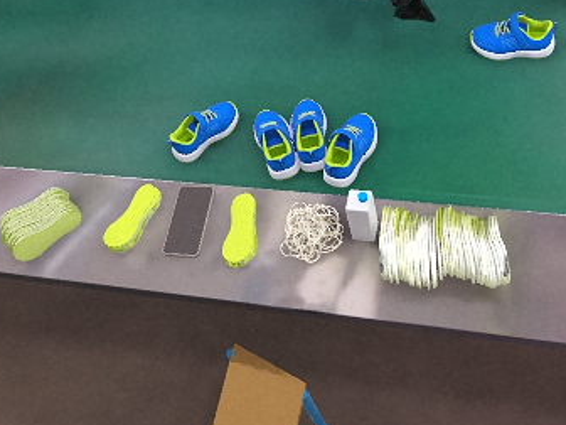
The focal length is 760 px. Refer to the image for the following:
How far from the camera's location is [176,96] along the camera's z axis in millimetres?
1725

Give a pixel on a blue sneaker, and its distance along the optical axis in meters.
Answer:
(314,139), 1.566 meters

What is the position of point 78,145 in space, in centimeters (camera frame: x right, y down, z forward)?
(-46.5, -15.1, 171.0)

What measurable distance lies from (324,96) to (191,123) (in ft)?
0.960

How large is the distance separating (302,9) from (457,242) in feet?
2.501

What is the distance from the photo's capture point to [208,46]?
178.6 cm

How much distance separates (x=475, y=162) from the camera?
4.851 ft

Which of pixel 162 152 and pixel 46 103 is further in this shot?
pixel 46 103

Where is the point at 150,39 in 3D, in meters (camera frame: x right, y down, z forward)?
(-0.321, -0.420, 1.837)

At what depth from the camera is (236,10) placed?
5.992ft

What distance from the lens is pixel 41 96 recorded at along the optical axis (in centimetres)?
181.4

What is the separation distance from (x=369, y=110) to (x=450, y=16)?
301 mm

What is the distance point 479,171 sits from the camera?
1.467 metres

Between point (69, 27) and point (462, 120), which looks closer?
point (462, 120)

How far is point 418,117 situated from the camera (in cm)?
156.1

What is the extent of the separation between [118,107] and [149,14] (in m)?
0.289

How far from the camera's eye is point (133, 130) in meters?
1.700

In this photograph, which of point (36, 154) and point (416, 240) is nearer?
point (416, 240)
